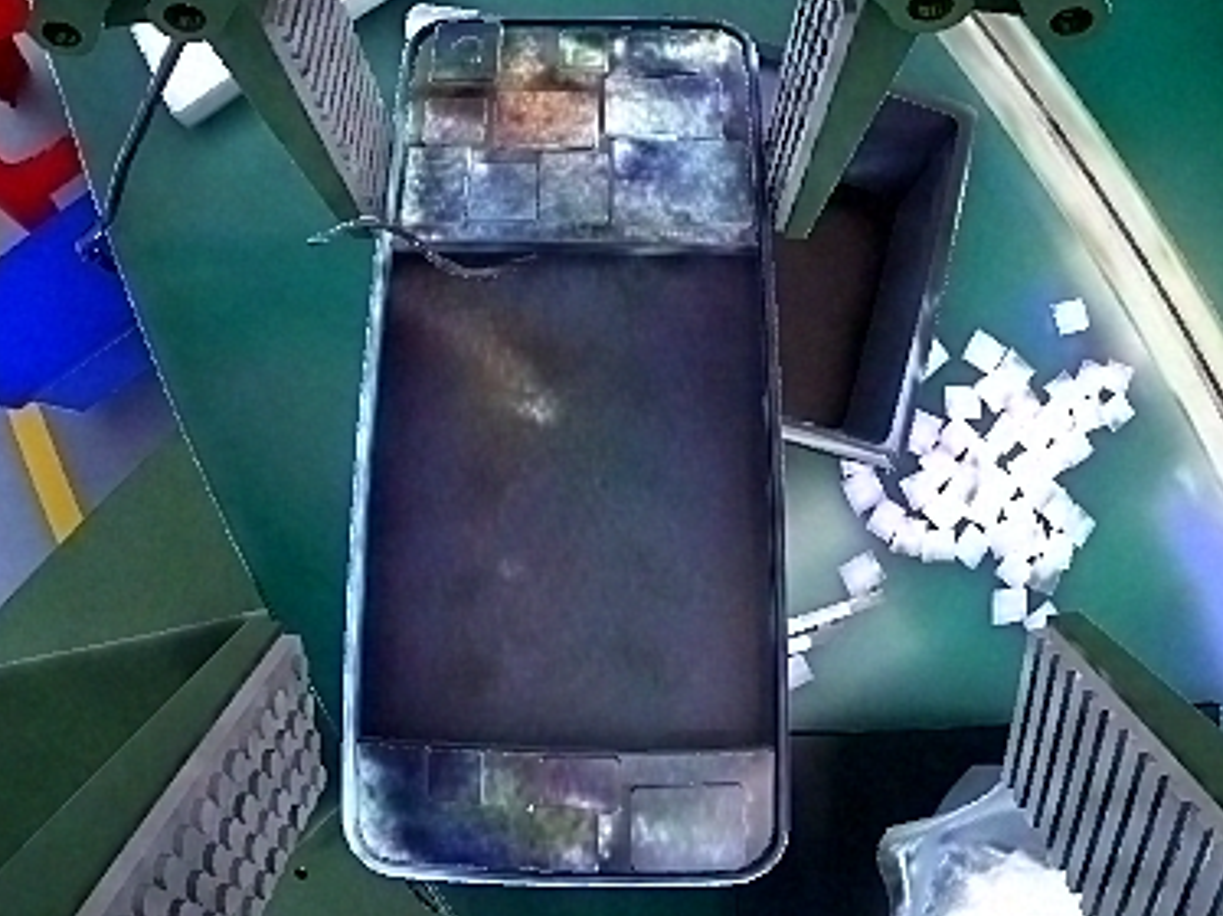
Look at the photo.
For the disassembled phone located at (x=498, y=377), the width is 0.076 metres.
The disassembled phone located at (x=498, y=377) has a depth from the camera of 0.167 metres.
